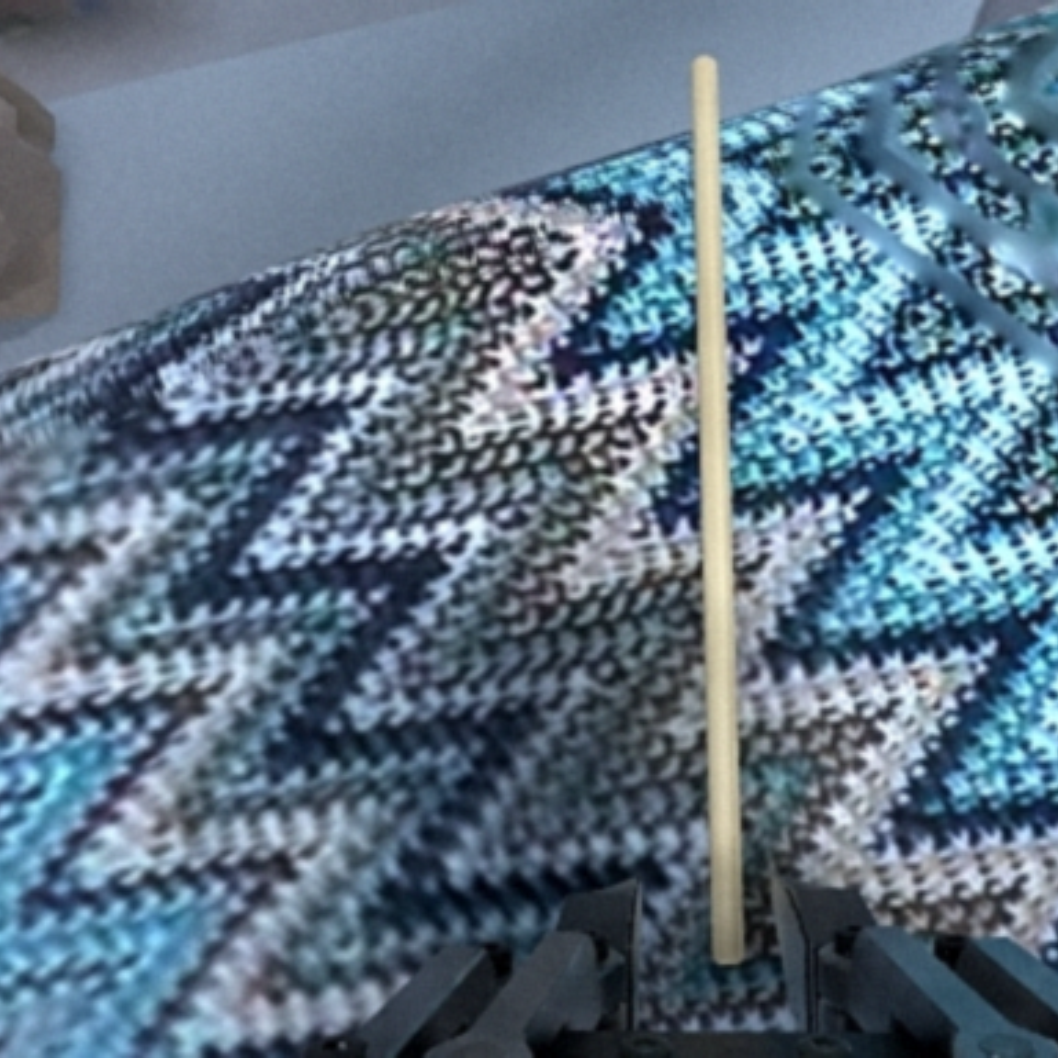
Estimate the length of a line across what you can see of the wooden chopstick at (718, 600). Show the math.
Actual size ≈ 19.6 cm
Edges: (704, 55), (728, 963)
Size in the image = √((728 − 704)² + (963 − 55)²) = 908 px
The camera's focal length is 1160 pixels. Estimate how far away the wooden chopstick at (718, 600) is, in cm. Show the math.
Depth = focal length × actual size / size in the image = 1160 × 19.6 / 908 = 25.0 cm
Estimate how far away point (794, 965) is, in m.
0.182
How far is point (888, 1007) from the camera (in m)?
0.137
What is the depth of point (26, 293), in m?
0.762
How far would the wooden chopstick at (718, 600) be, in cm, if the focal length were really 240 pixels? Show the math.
Depth = focal length × actual size / size in the image = 240 × 19.6 / 908 = 5.2 cm
